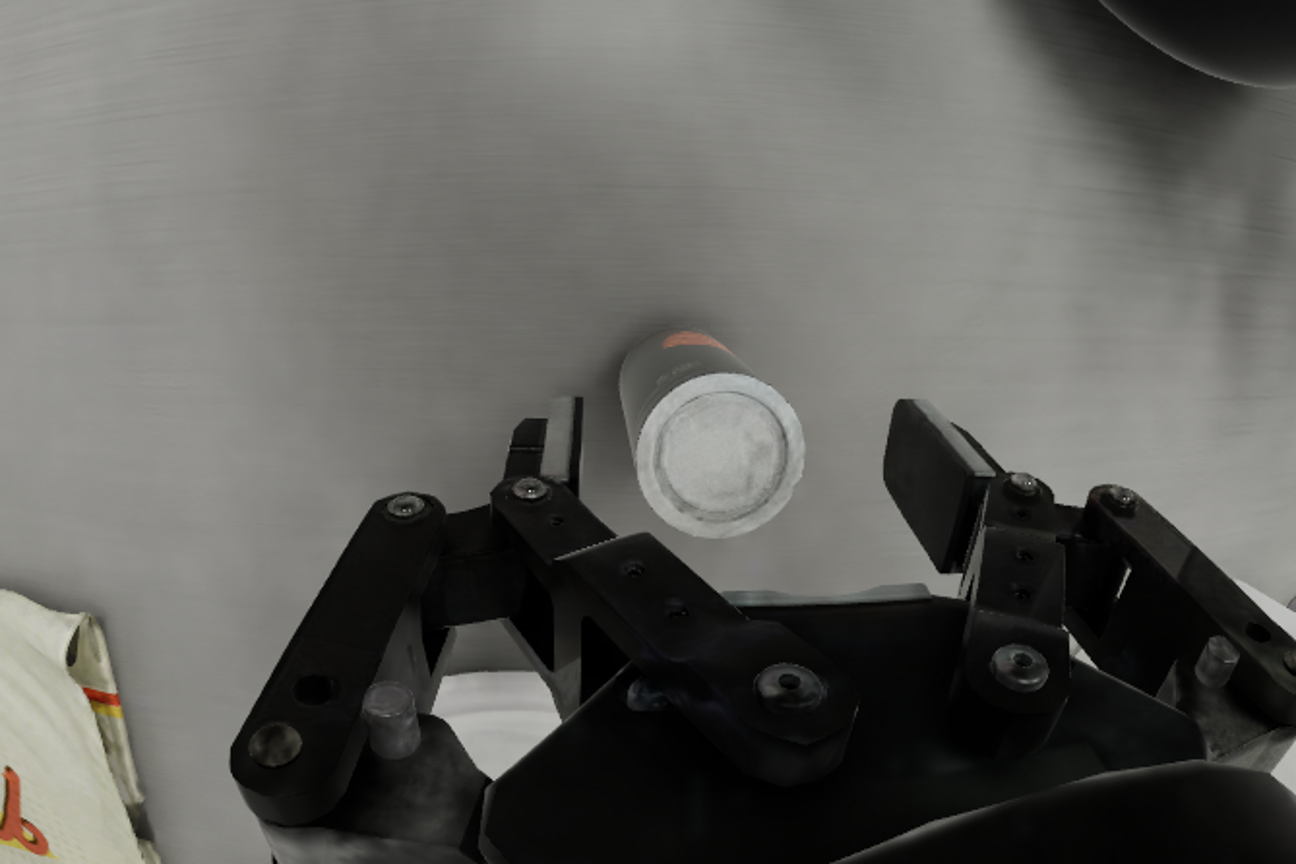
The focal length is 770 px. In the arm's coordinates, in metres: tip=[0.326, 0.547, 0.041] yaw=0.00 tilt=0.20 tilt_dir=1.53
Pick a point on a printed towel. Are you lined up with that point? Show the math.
Printed towel: pixel (0, 758)
Where the gripper would land: (731, 417)
Offset right in the picture ≈ -0.350 m
Offset up in the picture ≈ -0.232 m
Picture right, in the arm's axes = (cos(yaw), sin(yaw)) = (cos(0.00), sin(0.00)) = (1.000, 0.000)
Picture up, in the arm's axes = (-sin(yaw), cos(yaw)) = (0.000, 1.000)
Move = offset right * picture right + offset up * picture up = -0.350 * (1.000, 0.000) + (-0.232) * (0.000, 1.000) = (-0.350, -0.232) m
New position = tip + move = (0.326, 0.547) + (-0.350, -0.232) = (-0.024, 0.315) m
Length of the move = sqrt((-0.350)^2 + (-0.232)^2) = 0.420 m
Lined up (within 0.02 m)? 0.420 >= 0.02, so no
